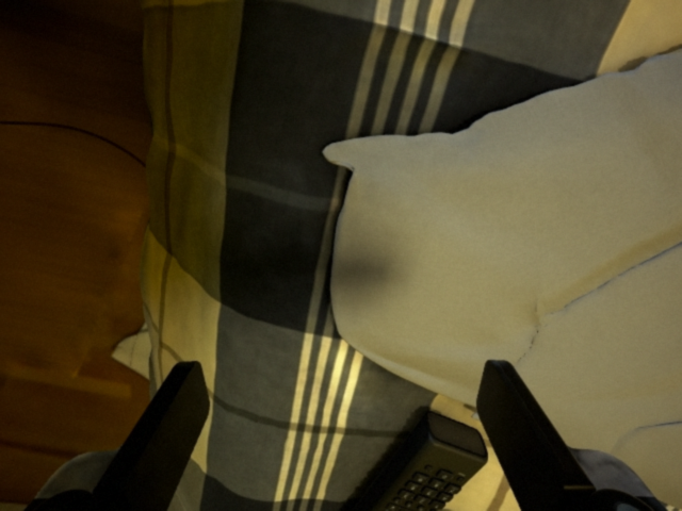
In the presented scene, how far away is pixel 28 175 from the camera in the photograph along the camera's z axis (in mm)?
783

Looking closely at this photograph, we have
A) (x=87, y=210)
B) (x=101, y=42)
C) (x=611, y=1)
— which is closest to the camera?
(x=611, y=1)

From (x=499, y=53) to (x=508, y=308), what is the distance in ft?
0.411

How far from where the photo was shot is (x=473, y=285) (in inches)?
6.89

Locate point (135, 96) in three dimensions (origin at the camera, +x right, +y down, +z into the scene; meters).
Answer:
(-0.448, -0.348, 0.713)

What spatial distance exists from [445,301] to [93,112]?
0.888 meters

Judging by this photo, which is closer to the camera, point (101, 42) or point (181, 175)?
point (181, 175)

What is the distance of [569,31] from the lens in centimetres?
13.7

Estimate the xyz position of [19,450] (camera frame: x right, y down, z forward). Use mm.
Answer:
(-1160, 706, 1178)

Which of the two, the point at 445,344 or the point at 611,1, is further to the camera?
the point at 445,344

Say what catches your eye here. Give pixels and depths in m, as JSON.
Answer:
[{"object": "black remote control", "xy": [431, 443], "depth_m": 0.207}]

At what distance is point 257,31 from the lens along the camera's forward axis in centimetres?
13.8

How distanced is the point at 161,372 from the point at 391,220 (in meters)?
0.240

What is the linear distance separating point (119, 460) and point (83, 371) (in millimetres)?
1265

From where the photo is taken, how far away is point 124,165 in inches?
30.39

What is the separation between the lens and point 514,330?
18.7 cm

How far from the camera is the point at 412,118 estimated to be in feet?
0.498

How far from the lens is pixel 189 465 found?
0.268 meters
